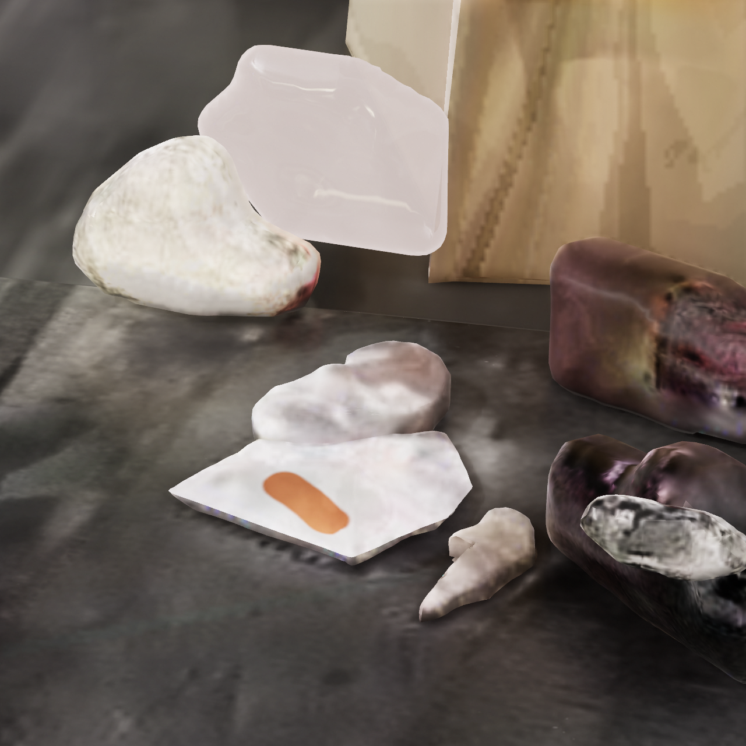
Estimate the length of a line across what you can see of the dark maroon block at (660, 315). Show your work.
Real size ~ 6.2 cm
Edges: (629, 412), (678, 260)
Size in the image = sqrt((678 - 629)**2 + (412 - 260)**2) = 160 px
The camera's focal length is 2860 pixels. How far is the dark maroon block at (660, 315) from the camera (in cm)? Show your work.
Depth = focal length * real size / size in the image = 2860 * 6.2 / 160 = 110.8 cm
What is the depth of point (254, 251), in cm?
115.5
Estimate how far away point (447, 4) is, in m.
1.213
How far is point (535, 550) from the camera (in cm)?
102.9
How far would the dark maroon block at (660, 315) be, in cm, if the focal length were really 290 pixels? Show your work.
Depth = focal length * real size / size in the image = 290 * 6.2 / 160 = 11.2 cm
